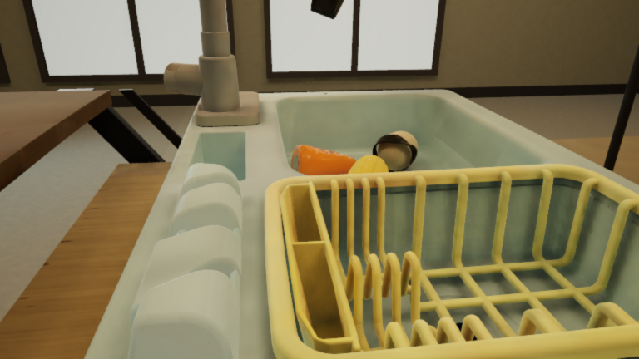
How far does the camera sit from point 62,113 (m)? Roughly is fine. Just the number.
0.38

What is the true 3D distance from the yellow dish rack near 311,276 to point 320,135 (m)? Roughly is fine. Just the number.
0.29

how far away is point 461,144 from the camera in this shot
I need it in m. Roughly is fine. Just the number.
0.39

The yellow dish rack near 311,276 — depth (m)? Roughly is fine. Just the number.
0.18

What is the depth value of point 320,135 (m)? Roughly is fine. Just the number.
0.45

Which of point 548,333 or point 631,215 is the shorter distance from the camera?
point 548,333

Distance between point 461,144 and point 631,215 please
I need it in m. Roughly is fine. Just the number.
0.18

